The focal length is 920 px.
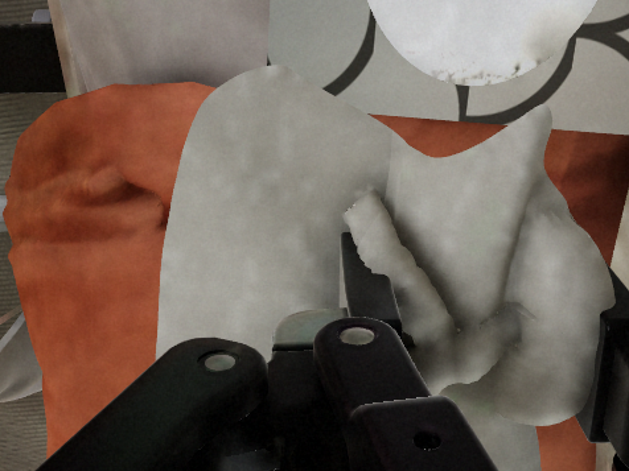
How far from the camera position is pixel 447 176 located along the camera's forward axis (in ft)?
0.490

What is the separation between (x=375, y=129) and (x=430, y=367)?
0.044 meters

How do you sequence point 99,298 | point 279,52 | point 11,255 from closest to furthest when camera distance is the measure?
1. point 279,52
2. point 99,298
3. point 11,255

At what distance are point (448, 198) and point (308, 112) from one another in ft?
0.107

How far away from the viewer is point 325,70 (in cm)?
25.3

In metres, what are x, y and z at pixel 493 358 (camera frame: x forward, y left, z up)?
(0.148, -0.029, -0.020)

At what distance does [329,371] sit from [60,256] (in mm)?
306

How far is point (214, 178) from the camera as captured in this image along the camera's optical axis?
0.545ft

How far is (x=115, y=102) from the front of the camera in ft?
1.267

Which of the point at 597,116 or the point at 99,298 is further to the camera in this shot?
the point at 99,298

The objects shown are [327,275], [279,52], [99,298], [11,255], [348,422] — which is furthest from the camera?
[11,255]

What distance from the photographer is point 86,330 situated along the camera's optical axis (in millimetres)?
391

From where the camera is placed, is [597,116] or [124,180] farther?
[124,180]

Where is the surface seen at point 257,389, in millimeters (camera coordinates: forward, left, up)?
(113, 7, -19)

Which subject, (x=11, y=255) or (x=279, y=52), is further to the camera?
(x=11, y=255)

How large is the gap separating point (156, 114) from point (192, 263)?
0.219 metres

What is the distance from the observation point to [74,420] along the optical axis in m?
0.403

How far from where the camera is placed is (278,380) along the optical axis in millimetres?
122

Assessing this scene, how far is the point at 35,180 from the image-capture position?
0.429 metres

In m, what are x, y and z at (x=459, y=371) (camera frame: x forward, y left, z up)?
(0.147, -0.023, -0.022)

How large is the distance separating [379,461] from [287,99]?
90 millimetres

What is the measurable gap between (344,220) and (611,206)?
0.807 ft

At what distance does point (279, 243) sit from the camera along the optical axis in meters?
0.165
